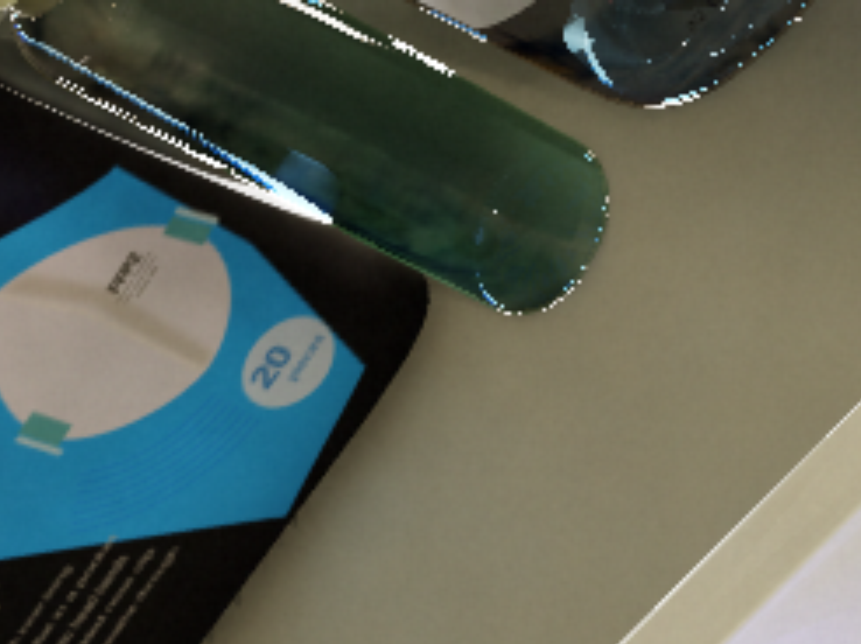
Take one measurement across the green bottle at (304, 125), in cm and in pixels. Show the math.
Physical size ≈ 3.7 cm
Edge pixels: (269, 194), (358, 21)
Size in pixels = √((358 - 269)² + (194 - 21)²) = 195 px
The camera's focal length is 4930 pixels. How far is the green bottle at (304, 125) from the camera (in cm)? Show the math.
Depth = focal length · physical size / size in pixels = 4930 · 3.7 / 195 = 93.5 cm
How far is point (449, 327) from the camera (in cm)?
100.2
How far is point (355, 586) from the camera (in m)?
1.002
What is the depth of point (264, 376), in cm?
99.1
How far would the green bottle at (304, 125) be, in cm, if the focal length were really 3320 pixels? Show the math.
Depth = focal length · physical size / size in pixels = 3320 · 3.7 / 195 = 63.0 cm
